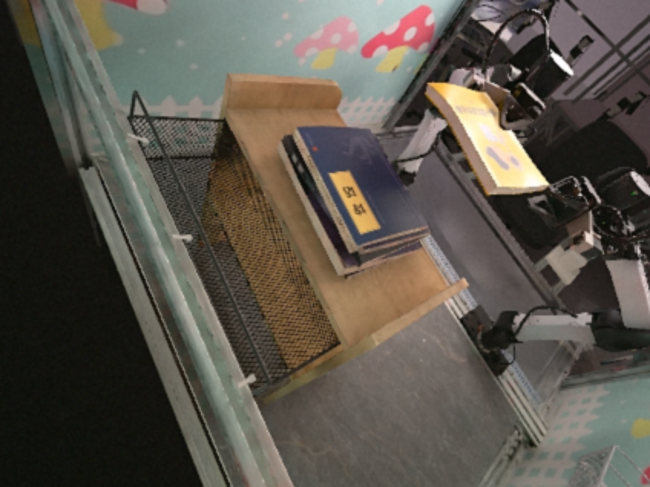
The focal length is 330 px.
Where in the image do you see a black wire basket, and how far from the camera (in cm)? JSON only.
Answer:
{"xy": [235, 147], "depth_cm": 55.9}

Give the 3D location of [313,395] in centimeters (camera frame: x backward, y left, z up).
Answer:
(-77.2, 1.2, -33.7)

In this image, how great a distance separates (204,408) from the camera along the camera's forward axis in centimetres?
70.1

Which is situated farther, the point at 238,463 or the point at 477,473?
the point at 477,473

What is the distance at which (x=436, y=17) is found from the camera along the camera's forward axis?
37.49 inches

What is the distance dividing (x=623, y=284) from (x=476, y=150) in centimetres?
51.3

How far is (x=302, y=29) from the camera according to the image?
80.5 cm

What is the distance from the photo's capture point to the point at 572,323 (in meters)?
0.744

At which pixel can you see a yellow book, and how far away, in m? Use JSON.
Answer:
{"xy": [500, 147], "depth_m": 0.468}

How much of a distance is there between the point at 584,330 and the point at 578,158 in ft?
5.671

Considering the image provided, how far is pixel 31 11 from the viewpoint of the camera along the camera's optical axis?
1.924ft

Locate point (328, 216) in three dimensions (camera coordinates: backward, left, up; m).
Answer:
(-0.428, -0.011, 0.036)

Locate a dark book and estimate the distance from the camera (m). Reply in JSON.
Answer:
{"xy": [331, 245], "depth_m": 0.407}

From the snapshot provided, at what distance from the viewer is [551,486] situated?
0.746 meters

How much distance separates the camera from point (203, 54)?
2.522 feet

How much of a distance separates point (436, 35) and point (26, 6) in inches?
39.56

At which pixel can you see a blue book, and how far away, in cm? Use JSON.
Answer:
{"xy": [345, 176], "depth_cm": 42.9}

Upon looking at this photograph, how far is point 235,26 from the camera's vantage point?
737 mm

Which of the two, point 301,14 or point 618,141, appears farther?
point 618,141

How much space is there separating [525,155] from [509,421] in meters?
0.810

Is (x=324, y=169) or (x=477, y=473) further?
(x=477, y=473)
